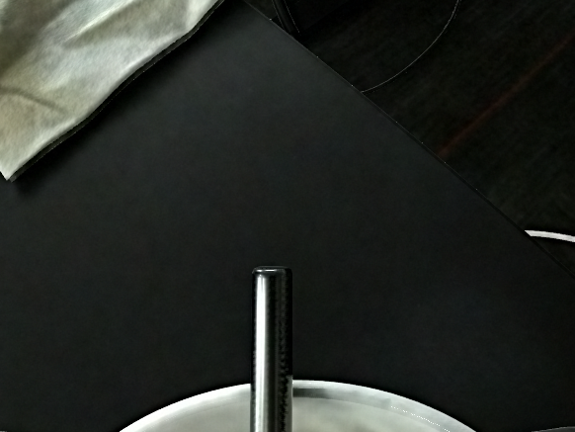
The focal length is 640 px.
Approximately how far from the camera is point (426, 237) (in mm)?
227

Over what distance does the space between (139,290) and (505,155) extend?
91.4cm

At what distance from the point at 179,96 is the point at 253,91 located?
0.105ft

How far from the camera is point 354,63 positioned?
1142mm

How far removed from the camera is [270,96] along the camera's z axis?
0.261 m

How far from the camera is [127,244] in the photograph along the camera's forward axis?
235 millimetres

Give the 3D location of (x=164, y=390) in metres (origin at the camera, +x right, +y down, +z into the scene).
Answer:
(-0.041, 0.060, 0.209)

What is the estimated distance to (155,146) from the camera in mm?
254

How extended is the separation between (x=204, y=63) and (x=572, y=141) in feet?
3.038

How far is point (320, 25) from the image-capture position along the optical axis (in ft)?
3.839

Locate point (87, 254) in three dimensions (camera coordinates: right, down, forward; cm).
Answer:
(-7.6, 1.6, 23.5)

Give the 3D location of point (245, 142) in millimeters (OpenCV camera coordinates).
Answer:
(-17, -29, 252)

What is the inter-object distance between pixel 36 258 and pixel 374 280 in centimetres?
12.9

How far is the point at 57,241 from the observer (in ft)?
0.781

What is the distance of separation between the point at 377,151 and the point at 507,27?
104.7cm

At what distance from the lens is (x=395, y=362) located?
0.681 ft

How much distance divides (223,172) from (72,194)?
0.205ft

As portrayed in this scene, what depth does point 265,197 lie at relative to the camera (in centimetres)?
24.0
